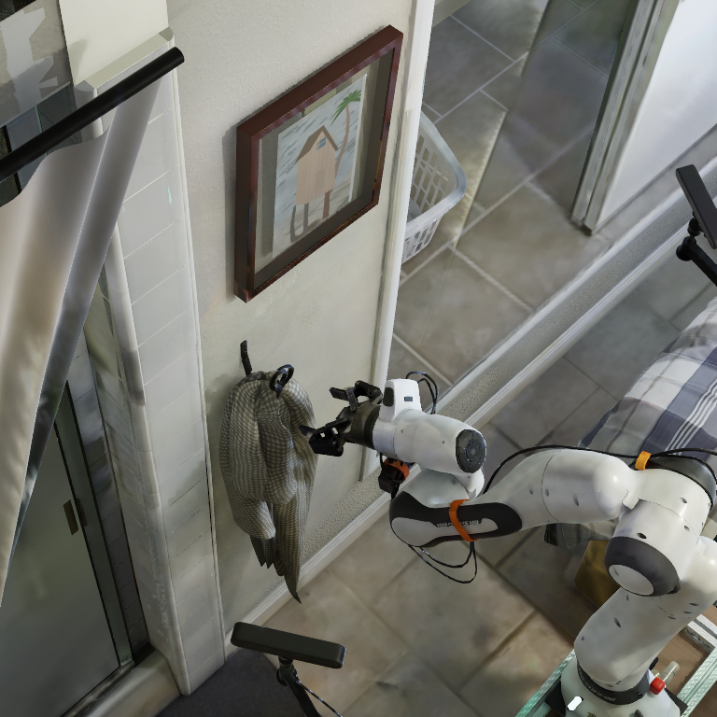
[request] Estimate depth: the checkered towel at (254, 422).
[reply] 237 centimeters
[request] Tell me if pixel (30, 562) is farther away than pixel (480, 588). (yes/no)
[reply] No
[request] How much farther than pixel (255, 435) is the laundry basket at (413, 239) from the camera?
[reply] 106 centimeters
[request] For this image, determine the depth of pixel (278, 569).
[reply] 296 centimeters
